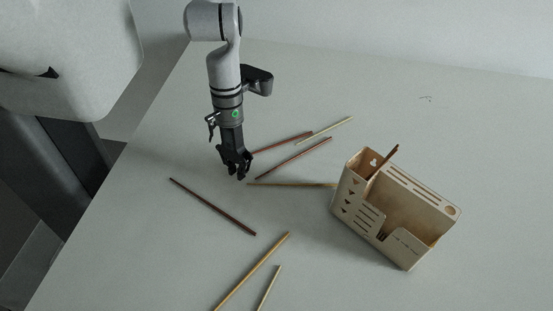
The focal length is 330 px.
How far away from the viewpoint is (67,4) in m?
0.40

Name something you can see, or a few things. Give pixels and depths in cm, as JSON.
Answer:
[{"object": "cream utensil holder", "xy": [404, 226], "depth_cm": 64.3}, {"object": "yellowish brown chopstick", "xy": [328, 185], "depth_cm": 77.4}]

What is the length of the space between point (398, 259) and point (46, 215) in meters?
0.86

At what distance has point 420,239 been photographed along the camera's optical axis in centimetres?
63.0

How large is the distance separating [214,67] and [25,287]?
0.94m

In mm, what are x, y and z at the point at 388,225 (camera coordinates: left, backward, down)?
(-232, -677, 146)

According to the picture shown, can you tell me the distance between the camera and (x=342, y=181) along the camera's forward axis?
0.64 m

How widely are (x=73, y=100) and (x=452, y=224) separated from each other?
2.081 ft

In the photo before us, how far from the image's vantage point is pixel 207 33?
0.50 m

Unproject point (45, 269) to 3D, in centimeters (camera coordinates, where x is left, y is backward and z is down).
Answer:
(71.5, -100.4, 35.3)

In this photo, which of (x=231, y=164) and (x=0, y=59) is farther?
(x=231, y=164)

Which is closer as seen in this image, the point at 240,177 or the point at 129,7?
the point at 129,7

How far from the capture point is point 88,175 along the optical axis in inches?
31.13

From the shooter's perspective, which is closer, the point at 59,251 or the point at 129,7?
the point at 129,7

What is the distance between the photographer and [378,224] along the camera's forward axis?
24.84 inches

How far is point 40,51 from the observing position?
15.74 inches

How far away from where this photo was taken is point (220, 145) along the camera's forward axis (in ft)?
2.27

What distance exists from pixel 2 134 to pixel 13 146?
3.3 centimetres
